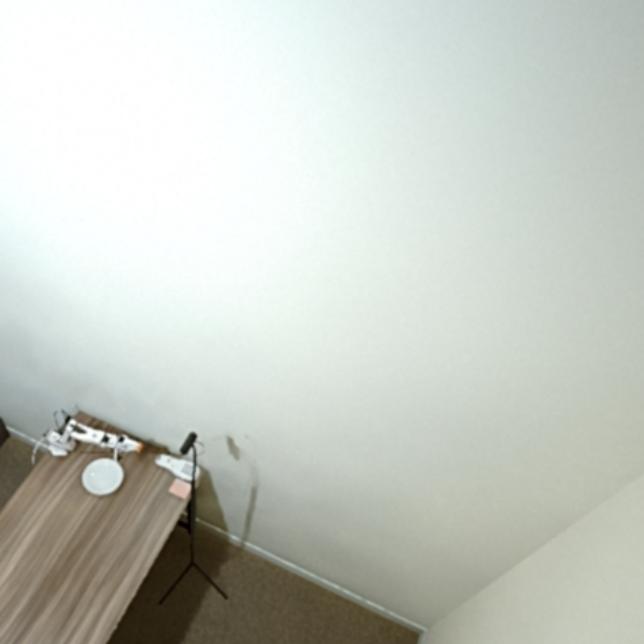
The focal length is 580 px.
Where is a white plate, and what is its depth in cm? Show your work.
Position in the image: (104, 475)
Edges: (85, 485), (120, 468)
Span in the image = sqrt((120 - 85)^2 + (485 - 468)^2) = 39 px
Physical span: about 16.6 cm
Depth = focal length * physical span / span in the image = 580 * 16.6 / 39 = 246.9 cm
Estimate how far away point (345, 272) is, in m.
1.468
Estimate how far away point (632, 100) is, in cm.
94.7
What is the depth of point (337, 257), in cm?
144.5
